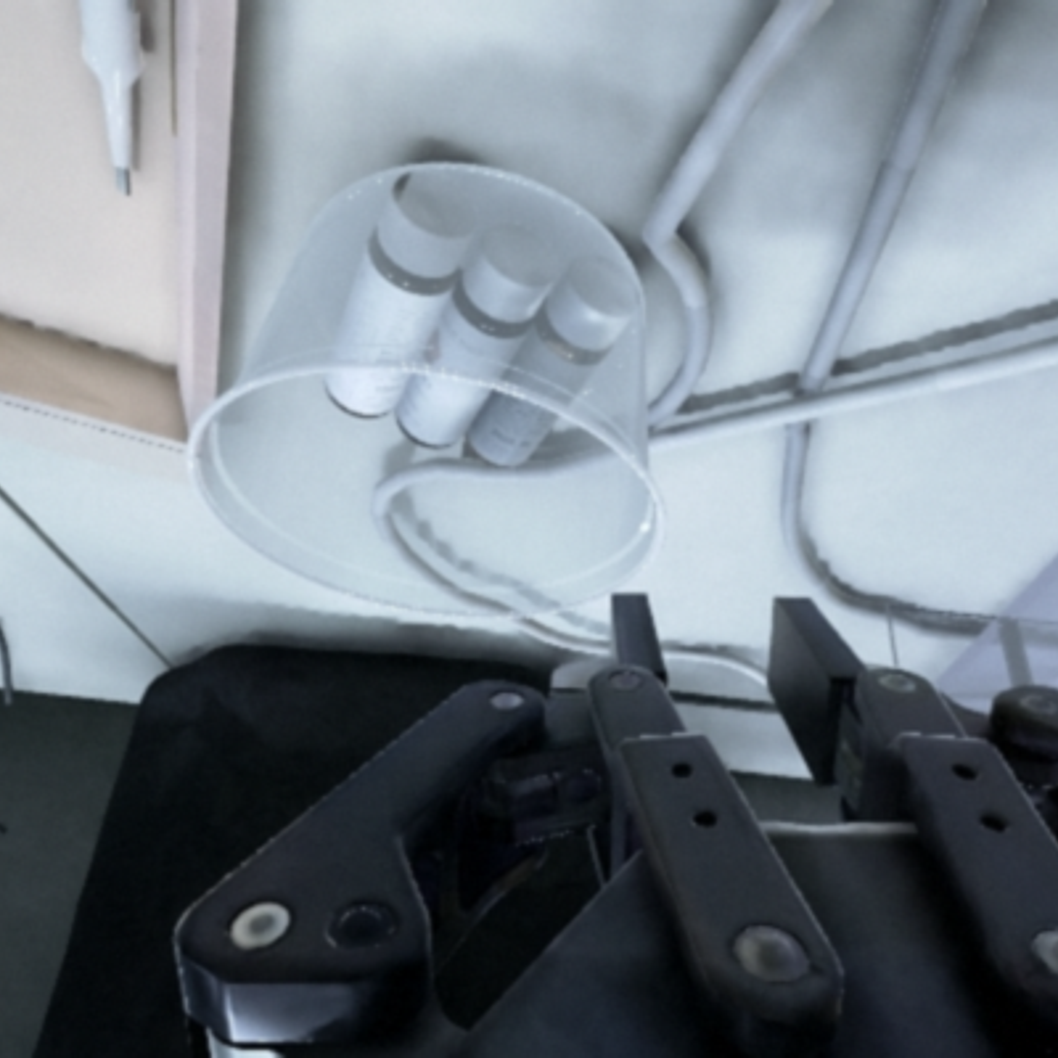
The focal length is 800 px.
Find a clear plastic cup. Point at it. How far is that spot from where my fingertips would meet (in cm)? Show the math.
Where the fingertips would meet: at (707, 638), depth ≈ 16.9 cm
Clear plastic cup: at (268, 464), depth ≈ 22.2 cm
Ahead = object depth − fingertip depth = 22.2 − 16.9 = 5.3 cm
Right of the fingertips ≈ -11.2 cm
Down from the fingertips ≈ -4.1 cm
Straight-line distance = √(ahead² + right² + down²) = √(5.3² + (-11.2)² + (-4.1)²) = 13.1 cm
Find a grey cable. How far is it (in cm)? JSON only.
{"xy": [913, 133], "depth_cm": 16.9}
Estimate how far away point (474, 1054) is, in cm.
6.7
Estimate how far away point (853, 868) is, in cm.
8.7
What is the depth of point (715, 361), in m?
0.246
